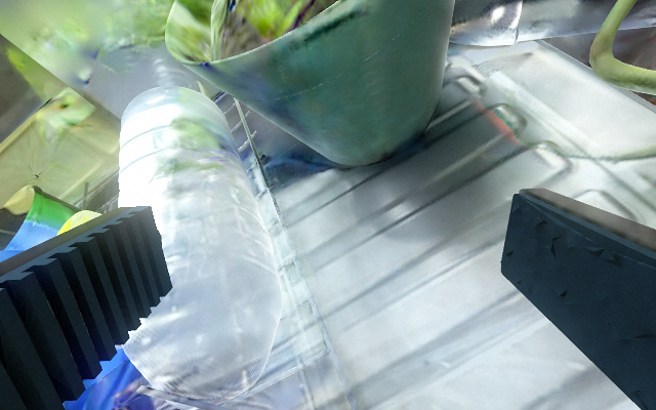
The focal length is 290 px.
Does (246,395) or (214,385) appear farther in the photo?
(246,395)

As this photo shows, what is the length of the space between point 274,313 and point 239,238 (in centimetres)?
3.8

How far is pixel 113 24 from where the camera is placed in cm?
25.5

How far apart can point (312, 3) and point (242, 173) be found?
0.105 m

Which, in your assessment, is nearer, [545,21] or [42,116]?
[545,21]

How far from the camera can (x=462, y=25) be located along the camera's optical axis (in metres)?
0.177

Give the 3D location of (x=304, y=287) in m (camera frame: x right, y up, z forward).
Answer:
(-0.013, -0.048, 0.167)

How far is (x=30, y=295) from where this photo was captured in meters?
0.042

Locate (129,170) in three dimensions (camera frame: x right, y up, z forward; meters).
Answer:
(-0.112, 0.019, 0.162)

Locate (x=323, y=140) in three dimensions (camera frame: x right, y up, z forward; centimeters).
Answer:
(-0.3, 3.6, 16.0)

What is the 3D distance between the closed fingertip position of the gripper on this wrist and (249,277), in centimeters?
6.4

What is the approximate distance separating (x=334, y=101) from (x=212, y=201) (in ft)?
0.247

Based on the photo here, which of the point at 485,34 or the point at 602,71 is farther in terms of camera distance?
the point at 485,34

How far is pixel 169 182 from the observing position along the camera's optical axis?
0.143 metres

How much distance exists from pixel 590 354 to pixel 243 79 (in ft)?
0.401

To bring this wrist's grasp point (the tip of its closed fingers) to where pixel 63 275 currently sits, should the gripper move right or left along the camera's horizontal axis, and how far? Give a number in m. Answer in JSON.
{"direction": "left", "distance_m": 0.044}

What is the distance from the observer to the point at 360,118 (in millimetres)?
138

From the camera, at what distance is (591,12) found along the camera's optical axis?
0.149 m

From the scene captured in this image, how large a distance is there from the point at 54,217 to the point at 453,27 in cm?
34.4

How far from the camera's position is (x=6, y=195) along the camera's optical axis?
28.5 centimetres

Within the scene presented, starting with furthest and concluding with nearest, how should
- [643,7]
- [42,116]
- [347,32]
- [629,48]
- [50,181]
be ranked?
[50,181]
[42,116]
[629,48]
[643,7]
[347,32]

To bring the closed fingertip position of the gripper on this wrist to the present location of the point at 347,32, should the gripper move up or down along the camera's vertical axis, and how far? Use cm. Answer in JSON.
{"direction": "up", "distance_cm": 6.5}

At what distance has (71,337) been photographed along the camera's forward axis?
50 millimetres

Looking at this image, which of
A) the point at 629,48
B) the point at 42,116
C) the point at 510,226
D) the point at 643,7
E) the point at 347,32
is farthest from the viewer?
the point at 42,116

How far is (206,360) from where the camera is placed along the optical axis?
10.7cm

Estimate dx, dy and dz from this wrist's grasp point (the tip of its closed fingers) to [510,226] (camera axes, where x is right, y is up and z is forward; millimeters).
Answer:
(45, 4, -4)

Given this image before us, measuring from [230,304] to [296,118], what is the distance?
8.7 cm
